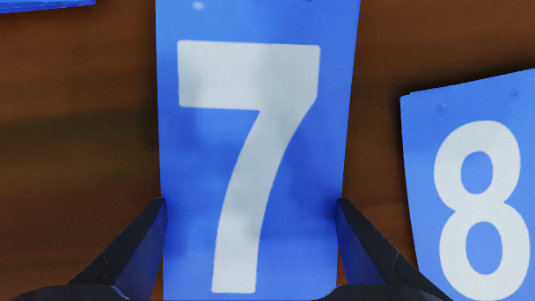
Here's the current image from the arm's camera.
Question: Would a move to the left bring the gripper in line with the blue card seen at (12, 5)?
Answer: Yes.

Question: Advance the TCP 1.4 inches along its approach direction: would it remain short of the blue card seen at (12, 5)?
Answer: Yes.

